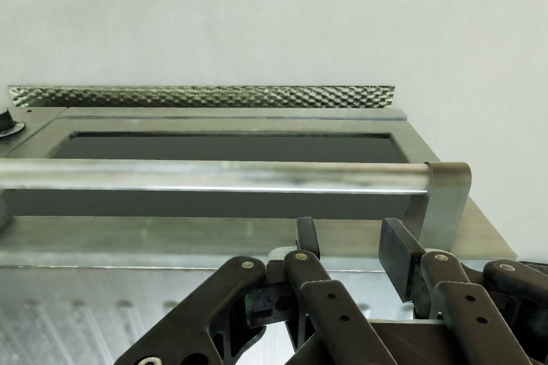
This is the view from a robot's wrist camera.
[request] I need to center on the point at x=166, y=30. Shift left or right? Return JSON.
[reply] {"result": "left"}
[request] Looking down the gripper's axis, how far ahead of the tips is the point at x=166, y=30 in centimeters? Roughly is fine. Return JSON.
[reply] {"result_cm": 24}
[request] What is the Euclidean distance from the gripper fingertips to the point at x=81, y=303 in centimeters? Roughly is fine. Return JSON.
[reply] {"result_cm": 16}
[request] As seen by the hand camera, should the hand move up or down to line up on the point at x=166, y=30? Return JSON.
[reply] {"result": "up"}
